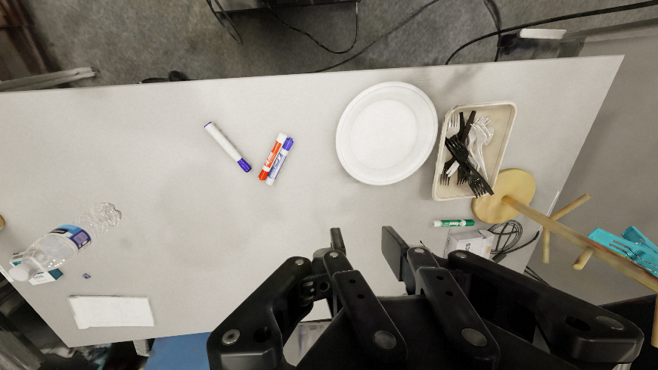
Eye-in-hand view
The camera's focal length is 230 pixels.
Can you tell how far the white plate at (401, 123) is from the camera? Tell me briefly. Depth: 50.7 cm.
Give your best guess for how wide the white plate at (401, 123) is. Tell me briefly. Maybe 22.4 cm.
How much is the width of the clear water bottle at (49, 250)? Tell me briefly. Just about 6.4 cm.
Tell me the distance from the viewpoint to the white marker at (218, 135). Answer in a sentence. I'd say 47.3 cm.
